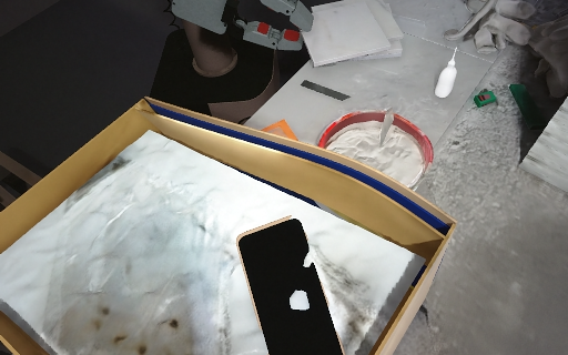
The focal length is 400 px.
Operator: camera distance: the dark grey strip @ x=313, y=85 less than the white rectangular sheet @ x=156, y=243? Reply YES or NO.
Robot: NO
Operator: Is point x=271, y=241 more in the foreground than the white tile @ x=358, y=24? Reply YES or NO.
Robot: YES
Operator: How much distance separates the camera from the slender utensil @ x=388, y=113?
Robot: 640 mm
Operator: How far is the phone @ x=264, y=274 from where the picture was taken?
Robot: 392 mm
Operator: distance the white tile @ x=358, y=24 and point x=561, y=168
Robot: 440 mm
